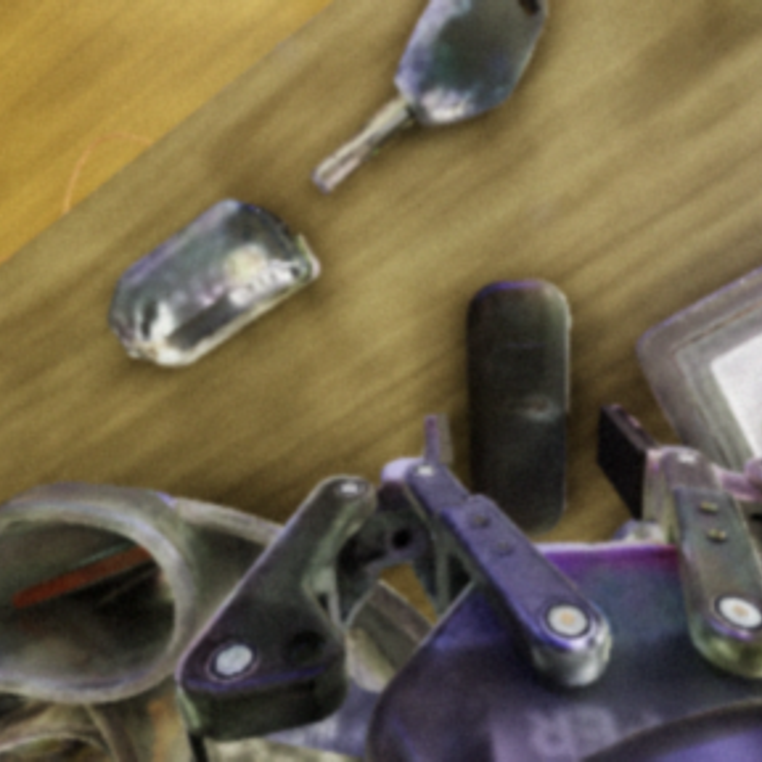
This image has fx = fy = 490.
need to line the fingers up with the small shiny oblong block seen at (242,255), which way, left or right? left
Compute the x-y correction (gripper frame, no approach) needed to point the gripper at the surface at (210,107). 10.4 cm left / 10.7 cm up
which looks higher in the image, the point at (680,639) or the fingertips the fingertips
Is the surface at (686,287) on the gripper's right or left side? right
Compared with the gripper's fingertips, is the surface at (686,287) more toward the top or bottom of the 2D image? top
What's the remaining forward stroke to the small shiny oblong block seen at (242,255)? 1.0 cm
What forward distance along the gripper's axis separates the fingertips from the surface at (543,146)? 2.4 cm
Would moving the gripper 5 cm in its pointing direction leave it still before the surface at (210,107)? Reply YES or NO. NO
